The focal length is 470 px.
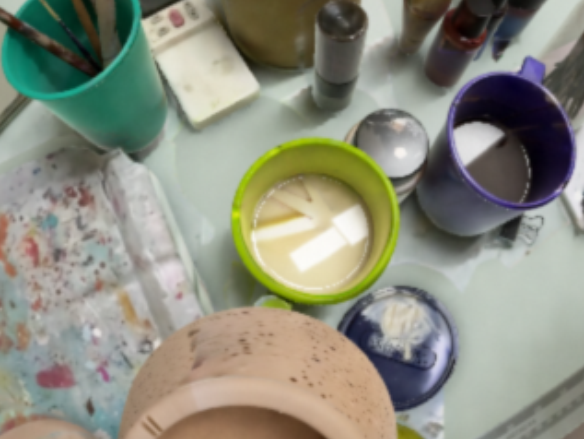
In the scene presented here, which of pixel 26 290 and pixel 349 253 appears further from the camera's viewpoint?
pixel 26 290

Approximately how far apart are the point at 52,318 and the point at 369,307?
22.5 centimetres

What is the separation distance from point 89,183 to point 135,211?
0.183ft

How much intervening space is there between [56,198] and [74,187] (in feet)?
0.057

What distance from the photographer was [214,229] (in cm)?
33.5

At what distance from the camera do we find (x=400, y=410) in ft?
0.994

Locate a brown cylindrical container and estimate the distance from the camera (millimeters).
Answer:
[279,28], 304 millimeters

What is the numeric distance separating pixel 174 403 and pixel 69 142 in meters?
0.302

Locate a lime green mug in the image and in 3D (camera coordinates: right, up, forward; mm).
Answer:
(319, 211), at (17, 5, 293)

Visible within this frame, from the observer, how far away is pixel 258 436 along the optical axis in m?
0.165

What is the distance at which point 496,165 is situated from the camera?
0.300 m

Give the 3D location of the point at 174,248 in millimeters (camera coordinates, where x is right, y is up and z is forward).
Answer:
(-75, -19, 295)

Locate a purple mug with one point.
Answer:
[505,161]

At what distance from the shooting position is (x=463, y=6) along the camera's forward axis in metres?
0.272

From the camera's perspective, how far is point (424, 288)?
0.328 meters

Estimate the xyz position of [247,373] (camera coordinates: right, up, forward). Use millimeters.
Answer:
(-10, -38, 111)

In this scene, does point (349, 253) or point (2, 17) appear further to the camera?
point (349, 253)

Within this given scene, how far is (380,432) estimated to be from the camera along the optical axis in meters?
0.121

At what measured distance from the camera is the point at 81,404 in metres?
0.301
